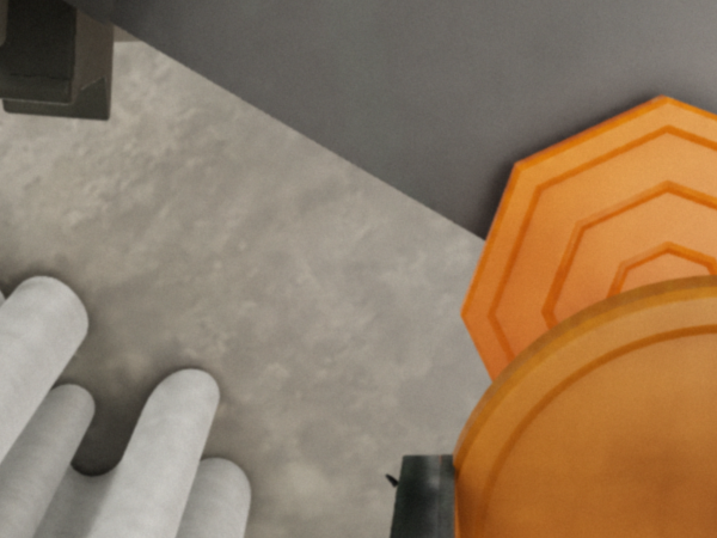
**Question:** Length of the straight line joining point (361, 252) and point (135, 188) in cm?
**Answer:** roughly 19.5cm

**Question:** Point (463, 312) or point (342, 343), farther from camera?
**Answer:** The farther one is point (342, 343).

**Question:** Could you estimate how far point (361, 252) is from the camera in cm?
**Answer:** I'd say 106.7cm.

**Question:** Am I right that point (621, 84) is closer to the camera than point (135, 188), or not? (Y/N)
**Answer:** Y

